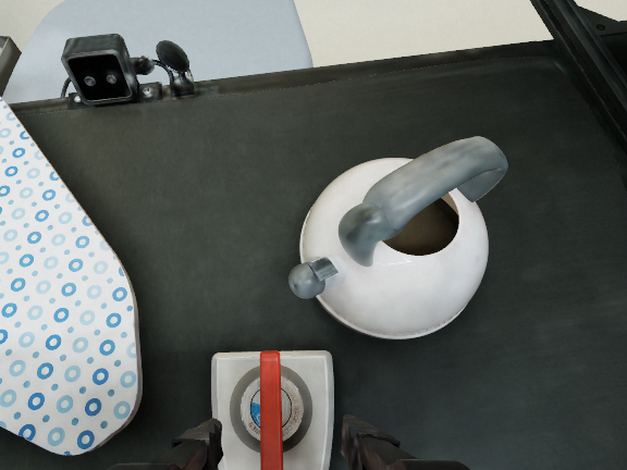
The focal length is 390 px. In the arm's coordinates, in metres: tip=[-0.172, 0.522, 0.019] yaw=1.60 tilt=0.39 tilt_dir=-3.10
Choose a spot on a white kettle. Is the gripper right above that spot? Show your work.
White kettle: at (419, 224)
Spot straight below the gripper: (281, 428)
Offset right in the image: about 0.105 m
Offset up in the image: about 0.135 m
Image right, in the arm's axes = (cos(yaw), sin(yaw)) = (cos(1.60), sin(1.60)) = (-0.029, 1.000)
Image up, in the arm's axes = (-sin(yaw), cos(yaw)) = (-1.000, -0.029)
Move = offset right * image right + offset up * image up = 0.105 * (-0.029, 1.000) + 0.135 * (-1.000, -0.029) = (-0.138, 0.101) m
Goal = tip + move = (-0.172, 0.522) + (-0.138, 0.101) = (-0.310, 0.623) m
Length of the move = sqrt((-0.138)^2 + 0.101^2) = 0.171 m
Lined up (within 0.02 m)? 0.171 >= 0.02, so no
